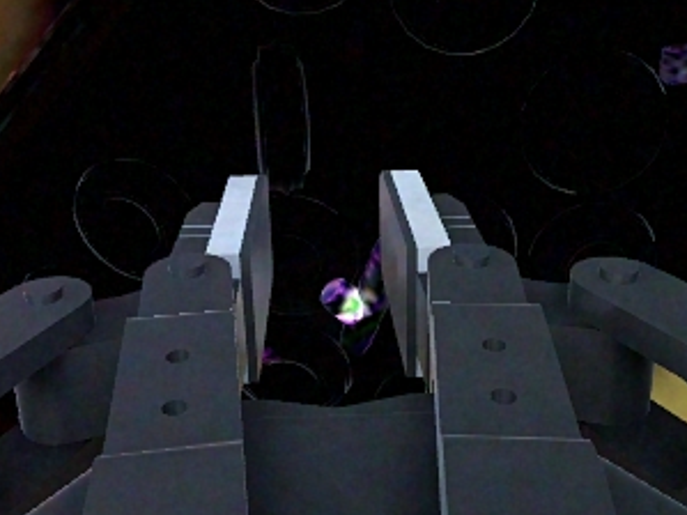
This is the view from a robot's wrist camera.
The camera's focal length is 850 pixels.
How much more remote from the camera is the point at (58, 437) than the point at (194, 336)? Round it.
0.02 metres.
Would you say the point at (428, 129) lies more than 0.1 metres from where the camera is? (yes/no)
Yes.
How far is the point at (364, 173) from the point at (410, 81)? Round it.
0.04 metres.
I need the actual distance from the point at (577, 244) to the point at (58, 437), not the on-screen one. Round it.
0.24 metres.
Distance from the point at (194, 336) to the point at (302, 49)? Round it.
0.22 metres.
